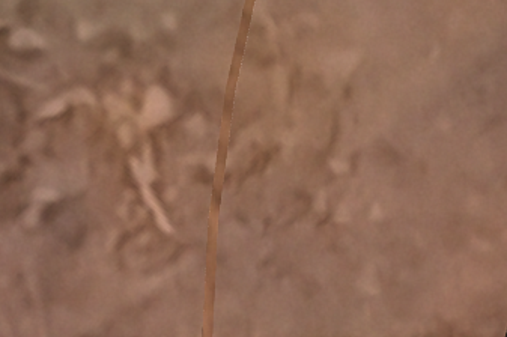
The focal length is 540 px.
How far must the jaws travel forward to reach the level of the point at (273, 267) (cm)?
approximately 14.5 centimeters
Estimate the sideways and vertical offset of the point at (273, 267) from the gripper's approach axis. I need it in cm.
right 2.0 centimeters; down 8.7 centimeters
